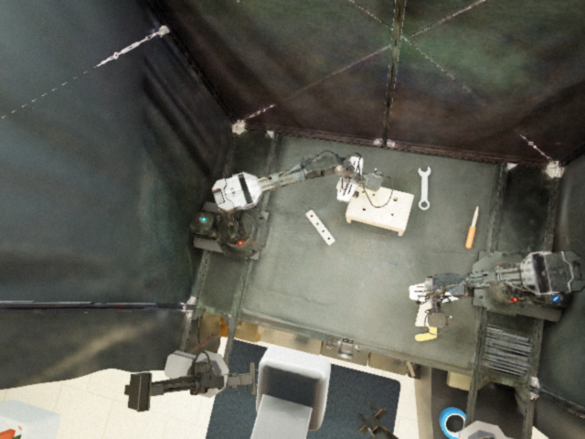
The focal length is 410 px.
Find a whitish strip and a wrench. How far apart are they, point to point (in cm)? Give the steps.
Whitish strip: at (313, 219), depth ≈ 154.9 cm
Wrench: at (424, 182), depth ≈ 150.4 cm
Offset in the image plane ≈ 42.7 cm
Depth offset = 154.9 - 150.4 = 4.5 cm
Distance = sqrt(offset in the image plane^2 + depth offset^2) = sqrt(42.7^2 + 4.5^2) = 42.9 cm
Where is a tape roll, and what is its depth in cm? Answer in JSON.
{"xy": [450, 412], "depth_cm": 147.9}
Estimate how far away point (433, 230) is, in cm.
147.2
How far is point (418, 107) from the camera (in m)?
1.249
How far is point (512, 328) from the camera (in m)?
1.363
